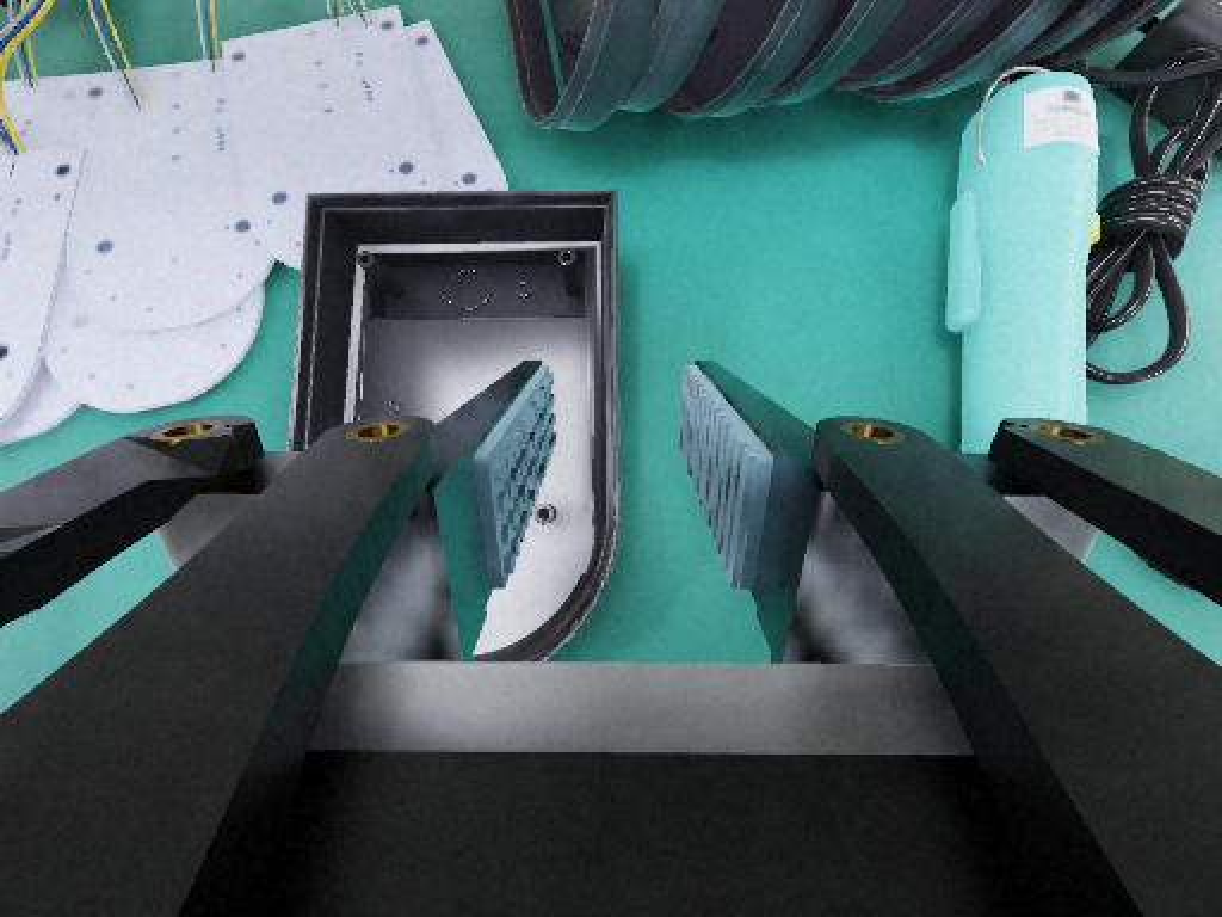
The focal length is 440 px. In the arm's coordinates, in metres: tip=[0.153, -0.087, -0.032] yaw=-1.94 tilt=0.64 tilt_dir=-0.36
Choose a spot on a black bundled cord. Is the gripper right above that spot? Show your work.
Black bundled cord: at (1137, 216)
Spot straight below the gripper: (617, 447)
Offset right in the image: about 0.208 m
Offset up in the image: about 0.097 m
Image right, in the arm's axes = (cos(yaw), sin(yaw)) = (cos(-1.94), sin(-1.94)) = (-0.361, -0.933)
Image up, in the arm's axes = (-sin(yaw), cos(yaw)) = (0.933, -0.361)
Move = offset right * image right + offset up * image up = 0.208 * (-0.361, -0.933) + 0.097 * (0.933, -0.361) = (0.015, -0.229) m
Goal = tip + move = (0.153, -0.087) + (0.015, -0.229) = (0.168, -0.316) m
Length of the move = sqrt(0.015^2 + (-0.229)^2) = 0.229 m
Lined up (within 0.02 m)? 0.229 >= 0.02, so no
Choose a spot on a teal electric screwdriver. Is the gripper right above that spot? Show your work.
Teal electric screwdriver: at (1008, 287)
Spot straight below the gripper: (617, 447)
Offset right in the image: about 0.145 m
Offset up in the image: about 0.060 m
Image right, in the arm's axes = (cos(yaw), sin(yaw)) = (cos(-1.94), sin(-1.94)) = (-0.361, -0.933)
Image up, in the arm's axes = (-sin(yaw), cos(yaw)) = (0.933, -0.361)
Move = offset right * image right + offset up * image up = 0.145 * (-0.361, -0.933) + 0.060 * (0.933, -0.361) = (0.004, -0.157) m
Goal = tip + move = (0.153, -0.087) + (0.004, -0.157) = (0.157, -0.244) m
Length of the move = sqrt(0.004^2 + (-0.157)^2) = 0.157 m
Lined up (within 0.02 m)? 0.157 >= 0.02, so no
